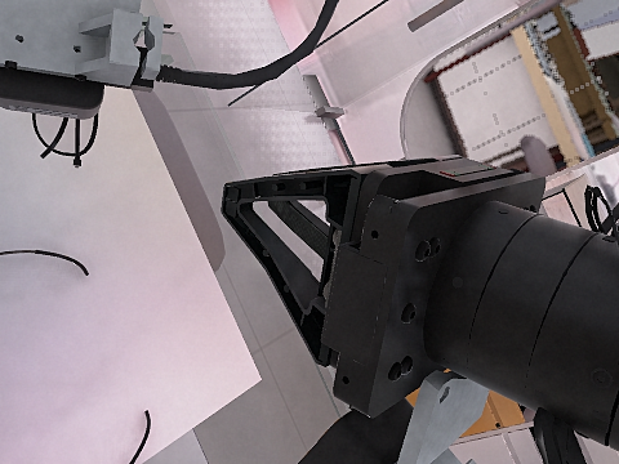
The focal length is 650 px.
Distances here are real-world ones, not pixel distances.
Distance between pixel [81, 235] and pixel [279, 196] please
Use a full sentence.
Measured in 3D, the distance from pixel [81, 235] to pixel [279, 196] is 10.6 inches.
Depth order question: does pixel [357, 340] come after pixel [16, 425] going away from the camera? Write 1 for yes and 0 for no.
0
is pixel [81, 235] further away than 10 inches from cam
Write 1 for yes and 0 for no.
1
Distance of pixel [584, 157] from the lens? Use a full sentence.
The z-distance from the camera to pixel [584, 157] is 80.5 inches.
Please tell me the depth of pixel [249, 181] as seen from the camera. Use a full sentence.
The camera depth at pixel [249, 181] is 9.6 inches.
